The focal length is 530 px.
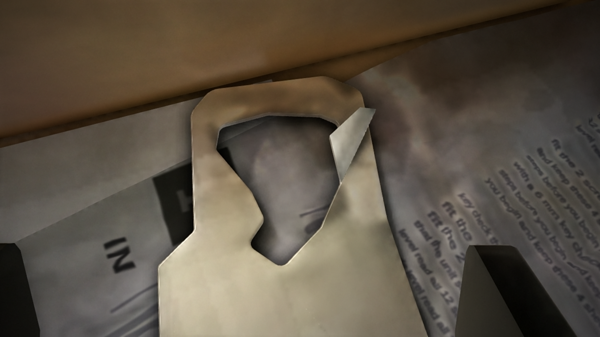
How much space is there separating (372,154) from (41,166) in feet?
0.28

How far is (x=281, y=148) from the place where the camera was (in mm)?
142

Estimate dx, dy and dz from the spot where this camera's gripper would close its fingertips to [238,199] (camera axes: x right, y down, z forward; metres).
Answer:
(-0.006, -0.009, 0.033)

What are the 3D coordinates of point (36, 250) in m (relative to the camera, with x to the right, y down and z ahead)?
(-0.063, 0.020, 0.127)

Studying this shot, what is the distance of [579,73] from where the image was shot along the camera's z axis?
159 millimetres

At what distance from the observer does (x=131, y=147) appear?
0.14 metres

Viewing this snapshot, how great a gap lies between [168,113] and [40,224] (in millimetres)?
43

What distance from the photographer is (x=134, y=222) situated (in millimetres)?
132

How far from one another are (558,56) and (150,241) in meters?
0.13

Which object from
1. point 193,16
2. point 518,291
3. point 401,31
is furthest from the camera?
point 401,31

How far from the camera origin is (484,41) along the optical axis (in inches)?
6.38

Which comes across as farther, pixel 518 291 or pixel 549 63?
pixel 549 63

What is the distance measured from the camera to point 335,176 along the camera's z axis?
13.9 centimetres

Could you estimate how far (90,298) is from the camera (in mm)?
123

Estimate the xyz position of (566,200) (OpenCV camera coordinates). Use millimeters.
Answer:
(69, 8, 139)

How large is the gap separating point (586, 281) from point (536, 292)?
0.07 metres

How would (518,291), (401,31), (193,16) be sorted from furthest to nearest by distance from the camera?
(401,31), (193,16), (518,291)

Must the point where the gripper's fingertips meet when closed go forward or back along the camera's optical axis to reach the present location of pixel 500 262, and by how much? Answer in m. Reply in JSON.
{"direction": "back", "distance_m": 0.018}

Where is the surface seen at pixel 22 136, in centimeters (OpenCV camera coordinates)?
(-7.3, -0.8, 14.2)

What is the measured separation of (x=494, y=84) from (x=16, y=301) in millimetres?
132

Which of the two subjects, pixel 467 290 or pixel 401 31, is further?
pixel 401 31

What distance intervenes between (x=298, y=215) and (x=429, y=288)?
0.118 ft

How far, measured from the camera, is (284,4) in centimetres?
13.0

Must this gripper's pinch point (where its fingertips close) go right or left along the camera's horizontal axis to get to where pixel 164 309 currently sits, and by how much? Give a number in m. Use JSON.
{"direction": "left", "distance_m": 0.020}

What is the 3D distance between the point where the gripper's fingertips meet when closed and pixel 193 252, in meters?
0.03

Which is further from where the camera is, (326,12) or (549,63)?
(549,63)

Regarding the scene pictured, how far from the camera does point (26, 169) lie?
13.6 cm
